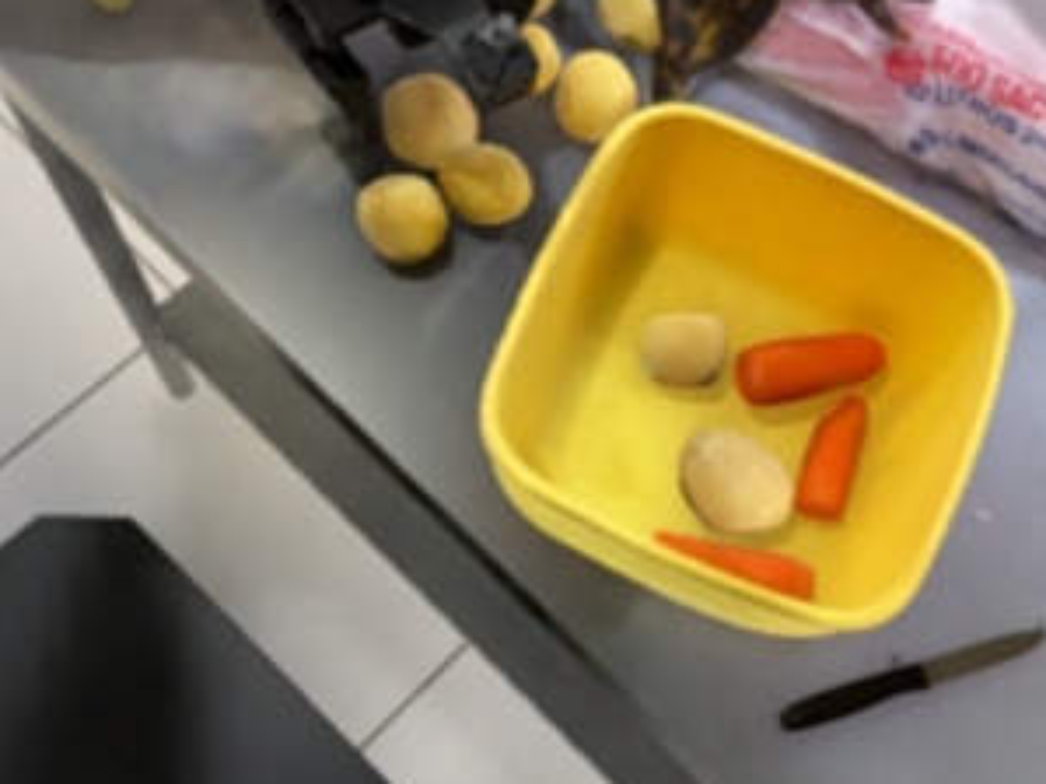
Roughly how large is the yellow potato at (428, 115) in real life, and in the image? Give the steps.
Physical size ≈ 4.7 cm
Edges: (428, 73), (428, 168)
Size in the image = 168 - 73 = 95 px
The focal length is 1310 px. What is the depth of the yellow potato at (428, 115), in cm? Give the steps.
Distance from the camera = focal length * physical size / size in the image = 1310 * 4.7 / 95 = 64.8 cm
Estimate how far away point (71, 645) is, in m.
1.249
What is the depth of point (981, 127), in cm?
69.5
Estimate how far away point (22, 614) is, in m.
1.251
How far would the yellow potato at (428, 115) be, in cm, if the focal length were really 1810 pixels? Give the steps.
Distance from the camera = focal length * physical size / size in the image = 1810 * 4.7 / 95 = 89.5 cm
